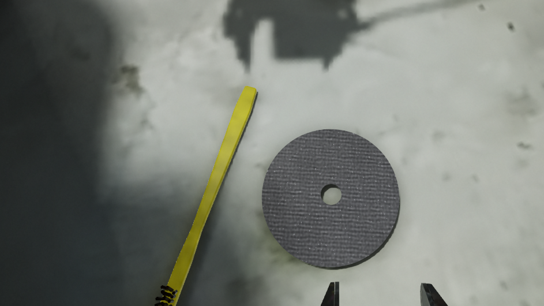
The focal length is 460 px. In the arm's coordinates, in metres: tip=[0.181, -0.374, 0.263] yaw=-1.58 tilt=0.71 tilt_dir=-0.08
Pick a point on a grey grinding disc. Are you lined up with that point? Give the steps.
Grey grinding disc: at (318, 150)
Spot straight below the gripper: (336, 290)
Error right in the picture ≈ -0.016 m
Error up in the picture ≈ 0.102 m
Picture right, in the arm's axes = (cos(yaw), sin(yaw)) = (cos(-1.58), sin(-1.58)) = (-0.009, -1.000)
Picture up, in the arm's axes = (-sin(yaw), cos(yaw)) = (1.000, -0.009)
Move = error right × picture right + error up × picture up = -0.016 × (-0.009, -1.000) + 0.102 × (1.000, -0.009) = (0.102, 0.015) m
Target = tip + move = (0.181, -0.374) + (0.102, 0.015) = (0.283, -0.359) m
Distance to move = √(0.102² + 0.015²) = 0.103 m
Lined up (within 0.02 m)? 0.103 ≥ 0.02, so no
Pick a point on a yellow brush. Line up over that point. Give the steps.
Yellow brush: at (249, 97)
Spot straight below the gripper: (336, 290)
Error right in the picture ≈ -0.073 m
Error up in the picture ≈ 0.147 m
Picture right, in the arm's axes = (cos(yaw), sin(yaw)) = (cos(-1.58), sin(-1.58)) = (-0.009, -1.000)
Picture up, in the arm's axes = (-sin(yaw), cos(yaw)) = (1.000, -0.009)
Move = error right × picture right + error up × picture up = -0.073 × (-0.009, -1.000) + 0.147 × (1.000, -0.009) = (0.148, 0.072) m
Target = tip + move = (0.181, -0.374) + (0.148, 0.072) = (0.329, -0.302) m
Distance to move = √(0.148² + 0.072²) = 0.165 m
Lined up before moving (within 0.02 m)? 0.165 ≥ 0.02, so no
